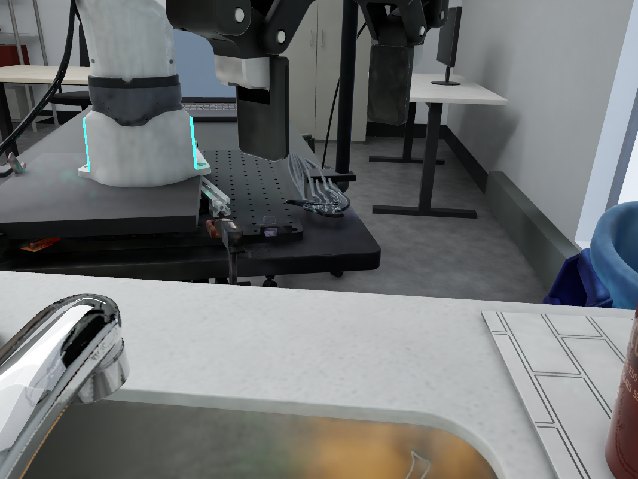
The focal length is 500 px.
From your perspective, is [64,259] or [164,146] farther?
[164,146]

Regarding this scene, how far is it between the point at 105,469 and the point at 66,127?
1.111 m

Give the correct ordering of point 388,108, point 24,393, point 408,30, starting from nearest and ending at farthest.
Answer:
point 24,393, point 408,30, point 388,108

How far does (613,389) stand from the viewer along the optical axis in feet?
1.111

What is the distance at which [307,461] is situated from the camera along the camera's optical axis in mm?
352

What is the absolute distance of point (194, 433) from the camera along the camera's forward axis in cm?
35.0

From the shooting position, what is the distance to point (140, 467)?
368mm

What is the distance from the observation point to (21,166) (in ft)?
2.362

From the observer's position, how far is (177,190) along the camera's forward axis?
66.8 cm

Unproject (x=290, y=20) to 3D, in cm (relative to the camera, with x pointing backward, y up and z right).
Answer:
(-17.0, 7.4, -1.0)

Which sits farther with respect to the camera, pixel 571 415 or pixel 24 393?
pixel 571 415

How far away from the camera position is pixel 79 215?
1.880 ft

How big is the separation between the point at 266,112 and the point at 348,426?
0.760 ft

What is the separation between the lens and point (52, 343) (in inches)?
5.15

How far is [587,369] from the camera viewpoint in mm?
358

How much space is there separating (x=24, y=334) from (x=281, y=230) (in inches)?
20.41

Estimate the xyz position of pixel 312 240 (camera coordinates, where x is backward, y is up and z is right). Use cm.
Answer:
(-66.6, -0.2, -0.9)

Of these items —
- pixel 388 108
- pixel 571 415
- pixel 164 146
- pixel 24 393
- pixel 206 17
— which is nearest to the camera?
pixel 24 393

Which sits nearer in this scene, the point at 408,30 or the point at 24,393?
the point at 24,393

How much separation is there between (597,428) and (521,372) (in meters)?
0.058

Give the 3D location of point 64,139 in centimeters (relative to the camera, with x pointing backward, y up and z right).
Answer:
(-114.5, 22.9, -58.4)

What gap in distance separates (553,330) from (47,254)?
0.554 m

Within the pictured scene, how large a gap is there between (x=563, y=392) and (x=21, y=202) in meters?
0.613
